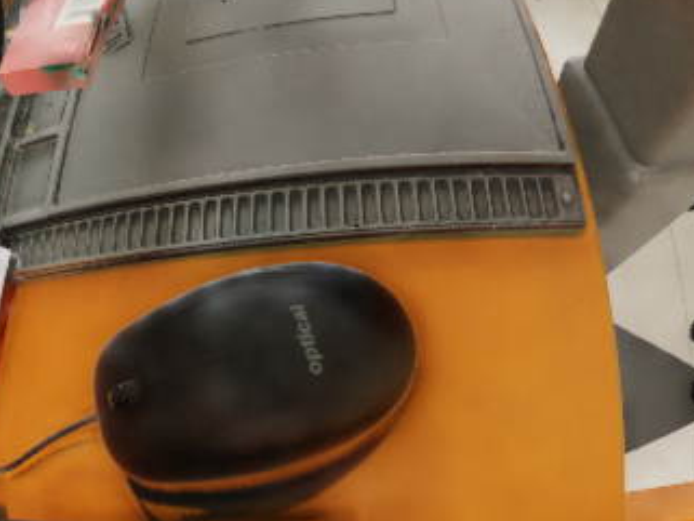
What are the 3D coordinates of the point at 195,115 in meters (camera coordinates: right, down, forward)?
(-0.063, -0.063, 0.198)

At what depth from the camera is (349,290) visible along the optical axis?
14.4 centimetres

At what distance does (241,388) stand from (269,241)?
6.6cm

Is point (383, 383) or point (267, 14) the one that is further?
point (267, 14)

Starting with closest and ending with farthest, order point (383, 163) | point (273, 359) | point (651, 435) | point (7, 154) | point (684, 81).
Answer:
point (273, 359) → point (383, 163) → point (7, 154) → point (684, 81) → point (651, 435)

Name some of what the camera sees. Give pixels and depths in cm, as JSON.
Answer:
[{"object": "black computer mouse", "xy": [230, 396], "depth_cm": 12.1}, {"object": "red small box", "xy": [70, 3], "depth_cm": 10.7}]

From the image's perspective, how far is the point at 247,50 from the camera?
20.7 cm

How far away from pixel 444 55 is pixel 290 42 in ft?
0.217

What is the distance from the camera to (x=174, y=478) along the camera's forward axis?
13.4cm

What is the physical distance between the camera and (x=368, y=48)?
0.655 ft

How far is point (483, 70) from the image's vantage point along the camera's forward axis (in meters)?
0.191

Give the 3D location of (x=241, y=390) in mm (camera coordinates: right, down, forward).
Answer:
(-27, 33, 122)

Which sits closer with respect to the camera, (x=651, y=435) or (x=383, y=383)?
(x=383, y=383)

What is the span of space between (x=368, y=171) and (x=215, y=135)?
6.5 cm

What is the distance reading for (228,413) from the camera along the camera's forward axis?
0.397ft

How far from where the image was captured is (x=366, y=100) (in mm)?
190

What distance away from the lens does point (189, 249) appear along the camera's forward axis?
177 mm

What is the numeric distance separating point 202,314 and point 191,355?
12mm
